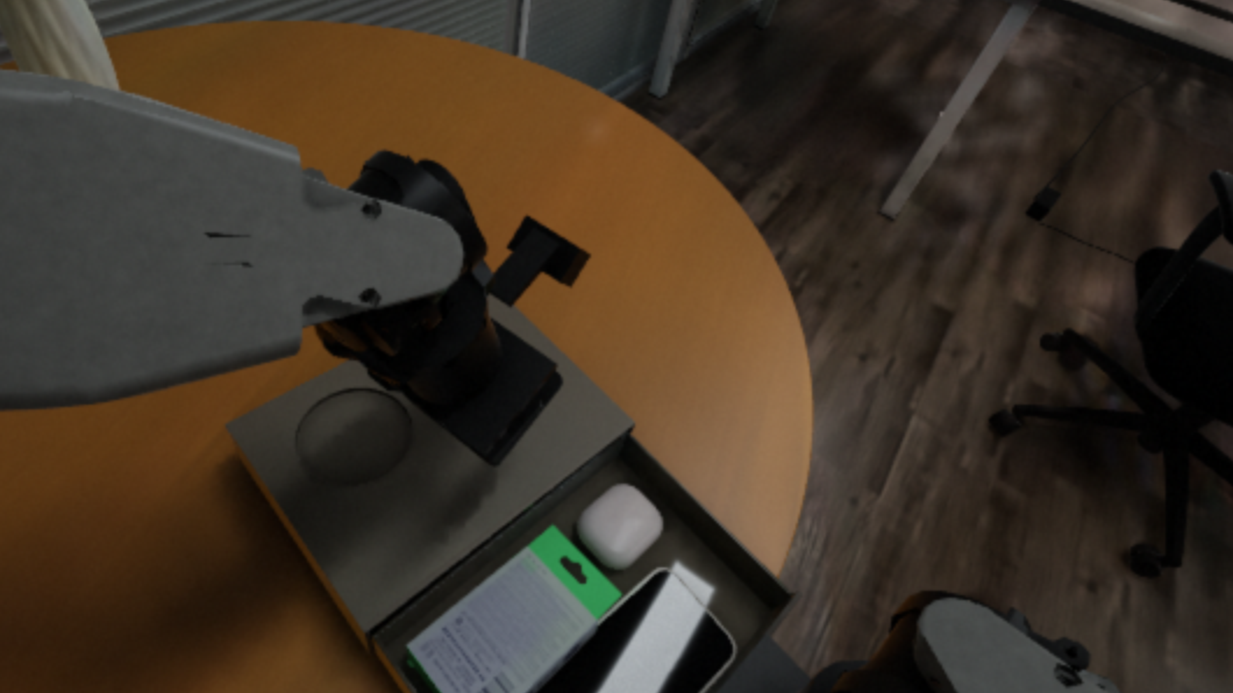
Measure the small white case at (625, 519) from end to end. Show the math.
True size ≈ 5.8 cm
Endpoints: (593, 552), (646, 499)
Size in the image = √((646 − 593)² + (552 − 499)²) = 75 px
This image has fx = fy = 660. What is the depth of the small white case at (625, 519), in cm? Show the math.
Distance from the camera = focal length × true size ÷ size in the image = 660 × 5.8 ÷ 75 = 51.0 cm
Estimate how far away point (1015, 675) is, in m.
0.196
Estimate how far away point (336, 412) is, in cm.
48.9
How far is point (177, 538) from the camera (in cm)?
46.0
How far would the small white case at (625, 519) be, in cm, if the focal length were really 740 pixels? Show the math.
Distance from the camera = focal length × true size ÷ size in the image = 740 × 5.8 ÷ 75 = 57.2 cm
